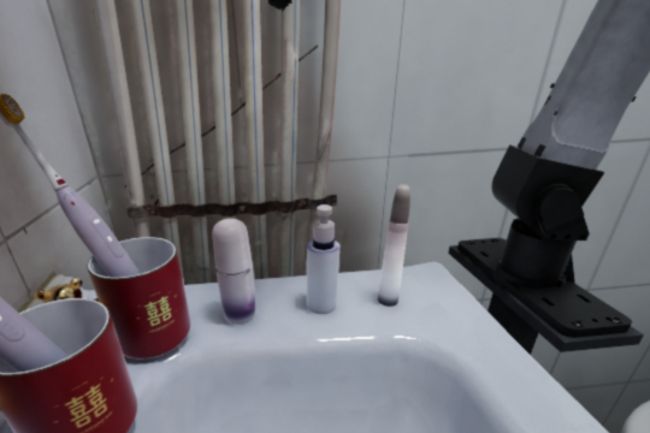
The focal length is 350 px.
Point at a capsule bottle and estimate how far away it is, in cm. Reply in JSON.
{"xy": [243, 291], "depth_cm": 37.3}
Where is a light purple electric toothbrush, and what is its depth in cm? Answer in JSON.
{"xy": [3, 321], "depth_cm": 22.7}
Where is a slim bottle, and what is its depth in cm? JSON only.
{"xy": [395, 235], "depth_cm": 37.0}
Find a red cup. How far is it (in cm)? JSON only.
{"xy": [37, 408], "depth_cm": 22.0}
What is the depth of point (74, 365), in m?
0.22
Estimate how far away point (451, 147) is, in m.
0.61
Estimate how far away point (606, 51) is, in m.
0.29
